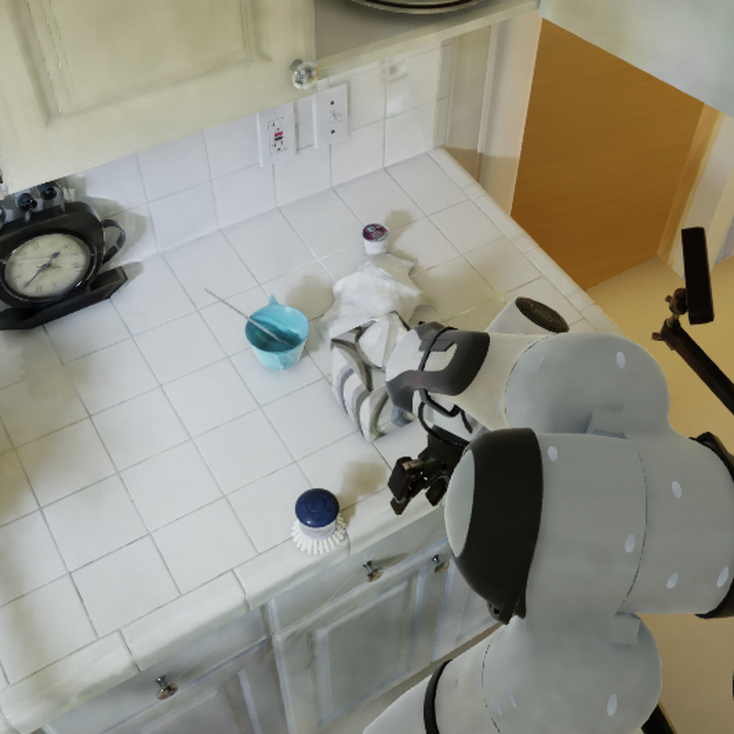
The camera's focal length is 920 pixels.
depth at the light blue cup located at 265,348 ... 1.47 metres.
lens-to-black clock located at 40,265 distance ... 1.43 metres.
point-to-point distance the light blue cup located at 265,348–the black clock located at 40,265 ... 0.36 metres.
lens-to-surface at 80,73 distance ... 0.94 metres.
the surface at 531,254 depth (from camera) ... 1.61 metres.
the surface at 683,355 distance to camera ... 1.27 metres.
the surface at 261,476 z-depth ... 1.33 metres.
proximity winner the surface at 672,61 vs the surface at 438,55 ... The surface at 672,61.
